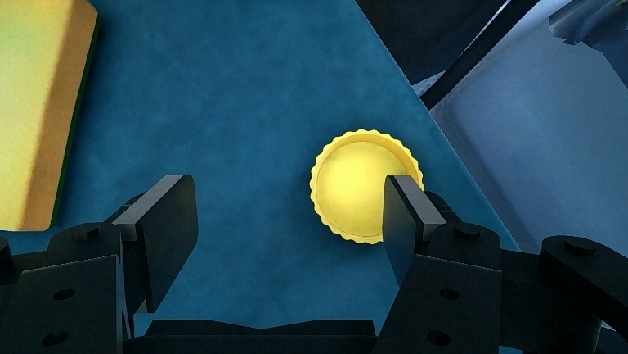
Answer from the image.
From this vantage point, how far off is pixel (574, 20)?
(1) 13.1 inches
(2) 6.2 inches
(1) 13.1 inches
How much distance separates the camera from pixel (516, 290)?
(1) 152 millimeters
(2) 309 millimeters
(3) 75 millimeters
(3) 75 millimeters
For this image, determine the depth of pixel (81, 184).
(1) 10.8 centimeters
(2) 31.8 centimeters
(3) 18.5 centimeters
(3) 18.5 centimeters
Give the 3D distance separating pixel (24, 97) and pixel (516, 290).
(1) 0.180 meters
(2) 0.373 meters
(1) 0.180 meters
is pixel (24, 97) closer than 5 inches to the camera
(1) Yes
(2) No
(2) No
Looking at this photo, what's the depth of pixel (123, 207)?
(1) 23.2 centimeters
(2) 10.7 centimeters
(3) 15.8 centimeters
(2) 10.7 centimeters
